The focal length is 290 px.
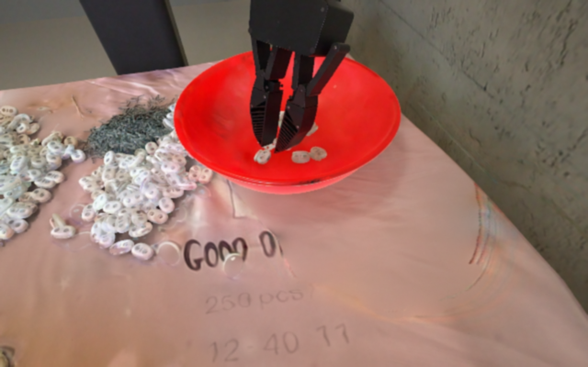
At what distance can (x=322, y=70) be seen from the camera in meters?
0.263

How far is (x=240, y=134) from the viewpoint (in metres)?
0.403

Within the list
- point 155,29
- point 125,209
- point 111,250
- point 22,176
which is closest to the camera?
point 111,250

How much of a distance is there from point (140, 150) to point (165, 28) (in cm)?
48.8

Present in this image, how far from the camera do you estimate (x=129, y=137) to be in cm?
38.4

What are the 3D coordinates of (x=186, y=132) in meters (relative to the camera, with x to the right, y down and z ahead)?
(-0.117, -0.055, 0.316)

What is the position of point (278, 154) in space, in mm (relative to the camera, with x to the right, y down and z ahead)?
(-20, -38, 382)

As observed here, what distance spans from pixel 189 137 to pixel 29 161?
0.698ft

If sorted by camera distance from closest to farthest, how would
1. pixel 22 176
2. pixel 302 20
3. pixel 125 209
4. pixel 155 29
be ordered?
pixel 302 20
pixel 125 209
pixel 22 176
pixel 155 29

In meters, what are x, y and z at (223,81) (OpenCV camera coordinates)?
(-0.096, -0.141, 0.399)

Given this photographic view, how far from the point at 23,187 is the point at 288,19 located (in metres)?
0.356

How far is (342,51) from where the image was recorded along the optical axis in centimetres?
25.6

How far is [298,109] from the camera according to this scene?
0.289 metres

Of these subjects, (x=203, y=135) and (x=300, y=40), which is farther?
(x=203, y=135)

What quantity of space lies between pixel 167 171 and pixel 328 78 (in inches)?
8.27

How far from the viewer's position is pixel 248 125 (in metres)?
0.415

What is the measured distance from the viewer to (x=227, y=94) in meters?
0.406

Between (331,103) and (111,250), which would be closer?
(111,250)

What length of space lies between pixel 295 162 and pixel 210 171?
0.348 feet

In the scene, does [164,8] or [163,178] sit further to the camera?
[164,8]

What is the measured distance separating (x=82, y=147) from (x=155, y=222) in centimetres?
18.3

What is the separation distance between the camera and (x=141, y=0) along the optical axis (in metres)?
0.656

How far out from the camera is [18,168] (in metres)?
0.341
